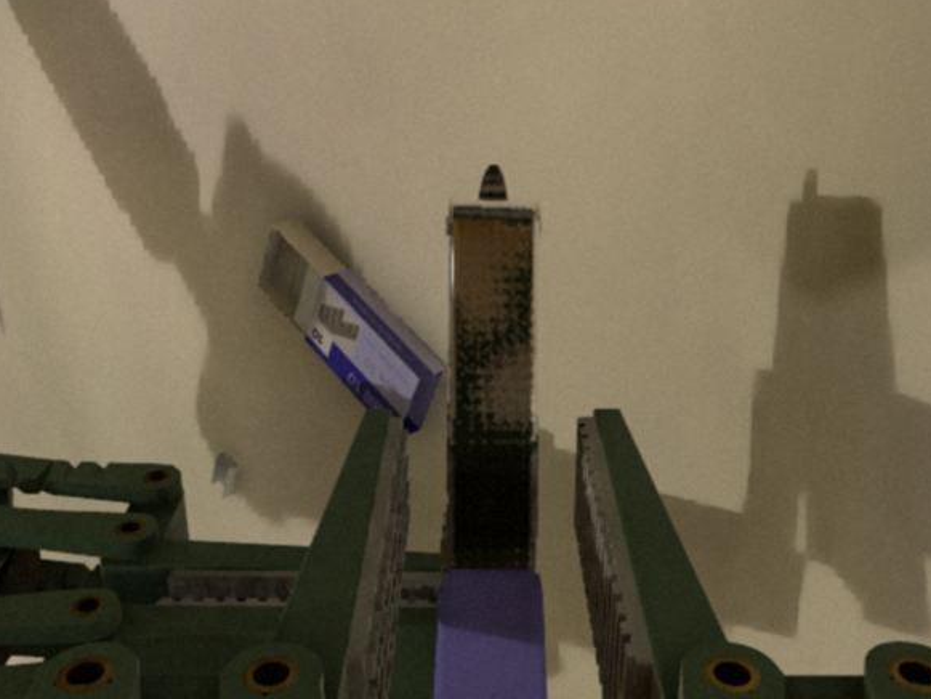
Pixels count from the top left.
In the left-right direction, point (140, 387) is displaced from the claw by 0.161 meters left.
The left/right gap between the gripper fingers and point (789, 316) measures 0.067 meters right.
Point (789, 316) lies ahead of the gripper tips, along the gripper axis, by 0.051 meters.
Point (140, 387) lies ahead of the gripper tips, along the gripper axis, by 0.278 meters.
The gripper, to aim squarely at point (789, 316), must move in the image up.
